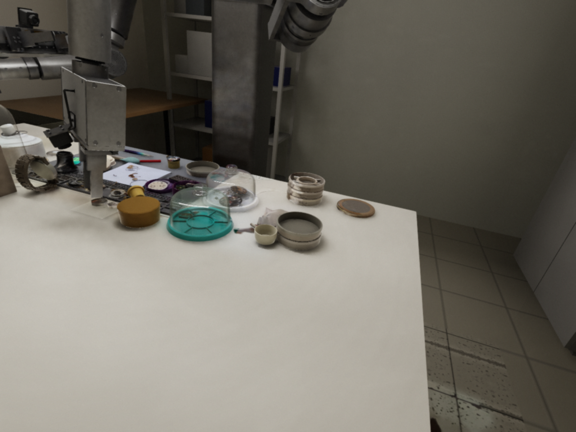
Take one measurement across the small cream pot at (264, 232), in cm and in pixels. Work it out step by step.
Actual size ≈ 3.2 cm
Opposite edges: (254, 234), (276, 234)
Size in the image = 276 − 254 = 22 px
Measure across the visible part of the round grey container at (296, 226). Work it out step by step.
Actual size ≈ 6.6 cm
Opposite edges: (276, 224), (322, 229)
Size in the image = √((322 − 276)² + (229 − 224)²) = 46 px
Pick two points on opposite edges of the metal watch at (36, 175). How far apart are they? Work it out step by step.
Actual size ≈ 5.5 cm
Opposite edges: (34, 190), (39, 156)
Size in the image = √((39 − 34)² + (190 − 156)²) = 34 px
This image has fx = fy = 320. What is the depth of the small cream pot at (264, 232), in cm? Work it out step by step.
Distance from the camera = focal length × actual size / size in the image = 320 × 3.2 / 22 = 46.5 cm
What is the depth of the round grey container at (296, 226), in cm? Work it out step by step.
Distance from the camera = focal length × actual size / size in the image = 320 × 6.6 / 46 = 45.9 cm
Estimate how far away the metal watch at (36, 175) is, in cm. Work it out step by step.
Distance from the camera = focal length × actual size / size in the image = 320 × 5.5 / 34 = 51.8 cm
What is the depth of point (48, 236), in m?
0.416
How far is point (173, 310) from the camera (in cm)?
32.7
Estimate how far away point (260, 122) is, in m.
0.950
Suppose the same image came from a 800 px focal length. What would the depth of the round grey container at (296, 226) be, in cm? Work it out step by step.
Distance from the camera = focal length × actual size / size in the image = 800 × 6.6 / 46 = 114.8 cm
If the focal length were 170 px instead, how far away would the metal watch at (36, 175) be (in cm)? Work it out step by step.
Distance from the camera = focal length × actual size / size in the image = 170 × 5.5 / 34 = 27.5 cm
